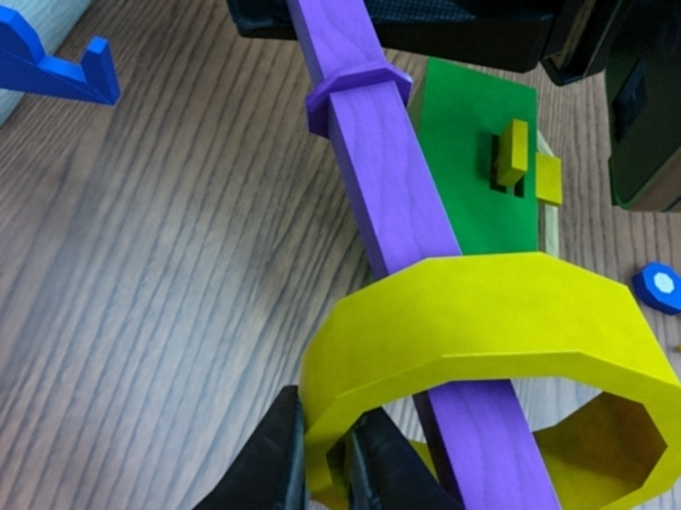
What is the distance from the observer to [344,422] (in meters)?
0.072

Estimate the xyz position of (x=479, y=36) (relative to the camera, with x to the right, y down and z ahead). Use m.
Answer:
(0.036, -0.056, 0.132)

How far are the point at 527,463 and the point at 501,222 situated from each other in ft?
0.502

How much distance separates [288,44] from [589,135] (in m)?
0.218

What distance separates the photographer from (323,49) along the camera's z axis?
10.8 cm

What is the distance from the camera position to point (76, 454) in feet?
0.707

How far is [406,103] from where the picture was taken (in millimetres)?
114

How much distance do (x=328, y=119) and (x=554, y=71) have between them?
9.1cm

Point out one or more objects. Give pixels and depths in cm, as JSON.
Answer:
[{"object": "blue octagonal tag", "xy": [659, 279], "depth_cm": 30.6}, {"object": "bar", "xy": [352, 117], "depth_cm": 10.2}]

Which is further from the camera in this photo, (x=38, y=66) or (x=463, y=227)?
(x=463, y=227)

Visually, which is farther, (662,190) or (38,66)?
(38,66)

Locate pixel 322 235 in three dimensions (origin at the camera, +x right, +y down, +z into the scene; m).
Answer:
(-0.010, -0.011, 0.284)

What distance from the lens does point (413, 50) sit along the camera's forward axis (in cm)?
13.8

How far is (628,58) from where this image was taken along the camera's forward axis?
10.3 cm

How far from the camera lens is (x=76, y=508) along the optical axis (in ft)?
0.681

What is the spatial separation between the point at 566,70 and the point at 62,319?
0.758ft

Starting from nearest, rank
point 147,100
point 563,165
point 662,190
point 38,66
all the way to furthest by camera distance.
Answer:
point 662,190 < point 38,66 < point 147,100 < point 563,165

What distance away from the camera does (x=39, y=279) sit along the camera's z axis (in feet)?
0.795
